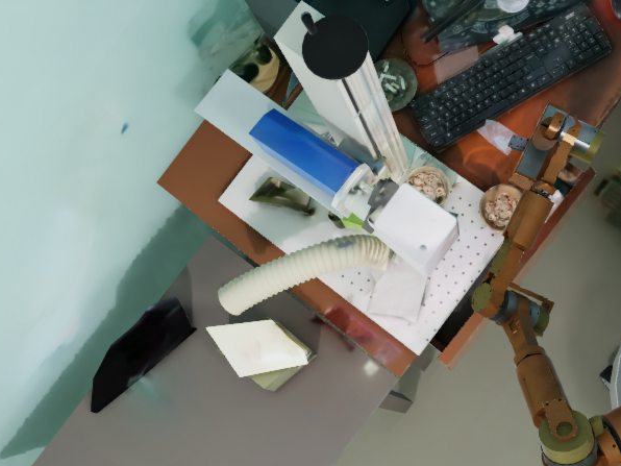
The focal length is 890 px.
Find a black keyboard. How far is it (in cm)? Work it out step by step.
Location: (450, 112)
Edges: (420, 130), (600, 24)
Size in pixels = sqrt((600 - 420)^2 + (130 - 24)^2) = 209 px
Real size ≈ 44.3 cm
Depth = focal length * real size / size in pixels = 890 * 44.3 / 209 = 188.6 cm
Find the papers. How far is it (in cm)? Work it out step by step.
Location: (264, 338)
Edges: (252, 322), (262, 372)
Size in pixels = sqrt((262 - 252)^2 + (372 - 322)^2) = 51 px
Real size ≈ 10.6 cm
Depth = focal length * real size / size in pixels = 890 * 10.6 / 51 = 185.0 cm
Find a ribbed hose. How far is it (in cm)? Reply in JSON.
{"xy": [330, 256], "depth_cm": 175.0}
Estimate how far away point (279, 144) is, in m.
1.62
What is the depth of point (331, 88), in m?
1.39
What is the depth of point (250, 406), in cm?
191.0
